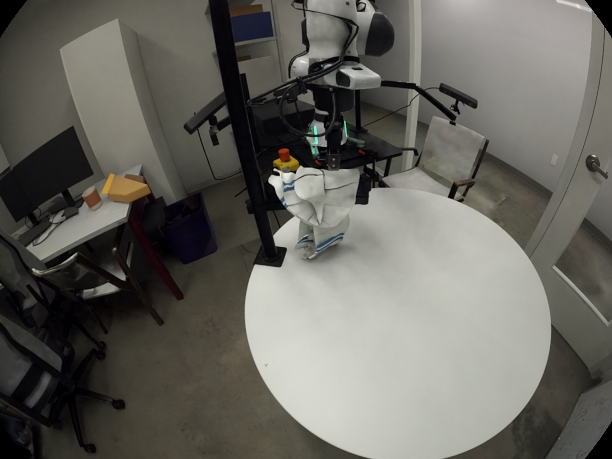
1. How far is the desk chair at (56,358) from where the picture was taken? I need it in m. Answer in JSON.
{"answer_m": 0.643}
2. How far is the white chair at (457,152) from where the picture was taken? I need it in m. Answer in JSON.
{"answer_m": 1.317}
3. How far is the white cloth towel at (310,195) from where the picture was taken? I need it in m. Answer in JSON.
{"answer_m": 0.497}
4. How far is the black stand at (231,85) from where the picture was taken? I need it in m. Answer in JSON.
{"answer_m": 0.399}
5. How far is the spot at pixel (338,131) from where the picture was taken? I need it in m. Answer in JSON.
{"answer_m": 0.393}
